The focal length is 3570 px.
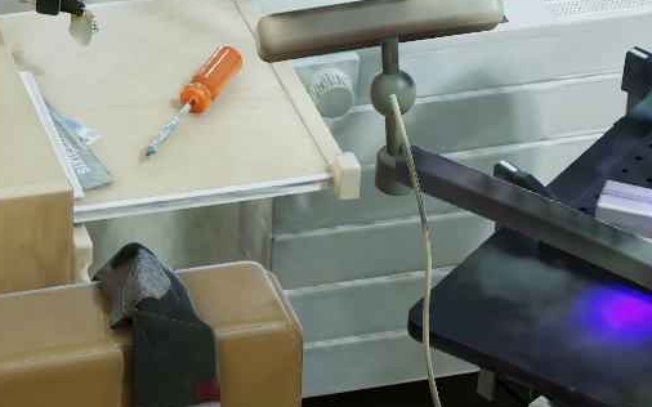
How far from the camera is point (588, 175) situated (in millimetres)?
3197

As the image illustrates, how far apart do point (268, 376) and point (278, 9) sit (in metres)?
0.682

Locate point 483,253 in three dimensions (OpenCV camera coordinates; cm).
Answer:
(13.7, 4.3, 309.1)

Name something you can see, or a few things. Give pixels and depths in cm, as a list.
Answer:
- keys (83, 22): 329.3 cm
- orange screwdriver (205, 77): 332.7 cm
- dark grey sock (163, 353): 302.2 cm

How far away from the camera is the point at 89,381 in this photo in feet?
9.922

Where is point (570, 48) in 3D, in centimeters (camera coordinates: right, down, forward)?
(25.3, -16.1, 369.6)

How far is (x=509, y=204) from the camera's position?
246.4cm

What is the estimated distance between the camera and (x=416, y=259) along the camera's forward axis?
3.783m

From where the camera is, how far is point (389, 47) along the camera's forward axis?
247.5 cm

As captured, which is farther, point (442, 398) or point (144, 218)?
point (442, 398)

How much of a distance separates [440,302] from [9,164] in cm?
42.3

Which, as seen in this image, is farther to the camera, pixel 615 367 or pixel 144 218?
pixel 144 218

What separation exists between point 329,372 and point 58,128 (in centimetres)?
64.9

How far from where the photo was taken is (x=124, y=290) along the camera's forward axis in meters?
3.039

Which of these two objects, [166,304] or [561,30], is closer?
[166,304]

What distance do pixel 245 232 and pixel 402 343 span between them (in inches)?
8.22

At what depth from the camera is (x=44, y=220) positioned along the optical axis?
10.341ft

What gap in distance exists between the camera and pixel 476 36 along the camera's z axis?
143.59 inches
